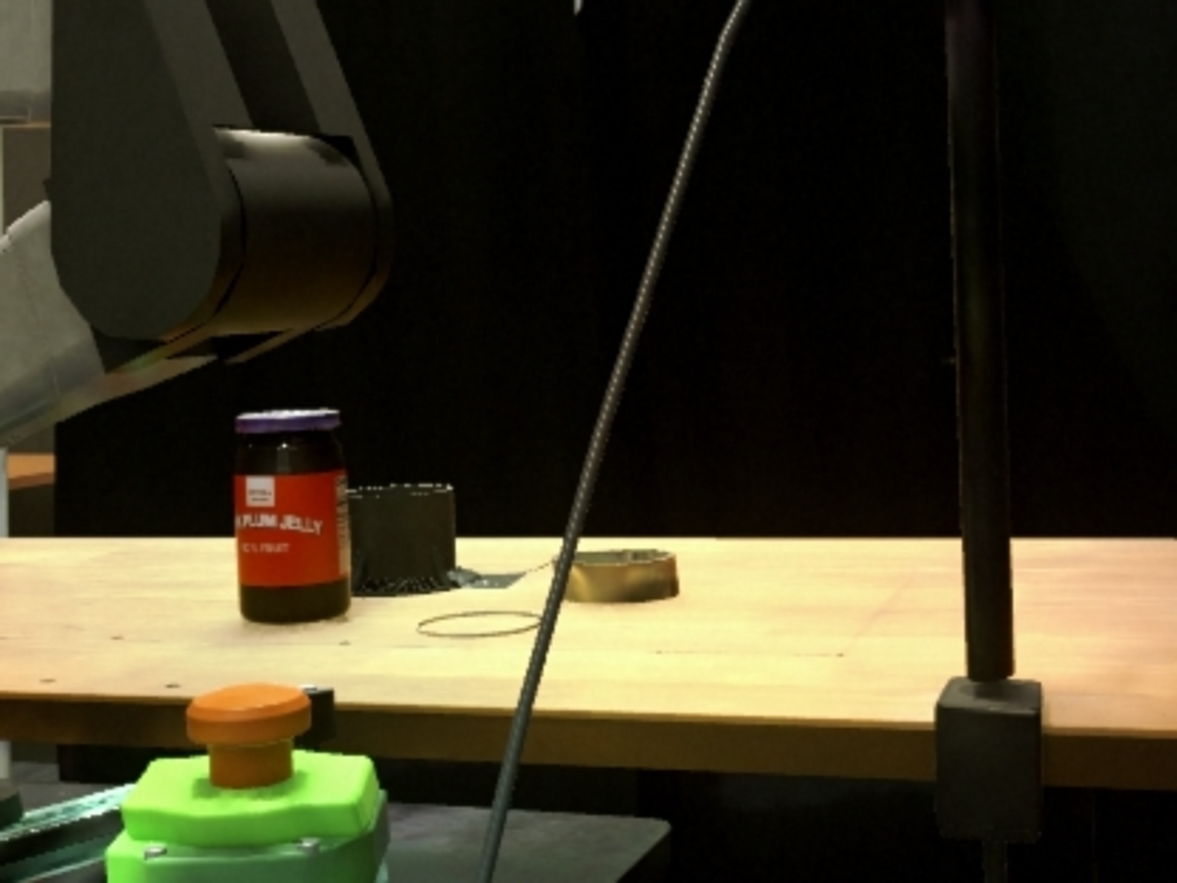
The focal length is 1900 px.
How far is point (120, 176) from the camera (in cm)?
54.2
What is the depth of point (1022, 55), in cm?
168.9
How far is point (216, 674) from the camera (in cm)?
104.9
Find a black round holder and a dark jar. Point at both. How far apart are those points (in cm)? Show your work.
Black round holder: at (397, 553), depth: about 130.8 cm
Dark jar: at (306, 570), depth: about 119.1 cm
Offset across the image: about 4.4 cm
Depth offset = 130.8 - 119.1 = 11.7 cm
Straight-line distance = sqrt(offset across the image^2 + depth offset^2) = sqrt(4.4^2 + 11.7^2) = 12.5 cm
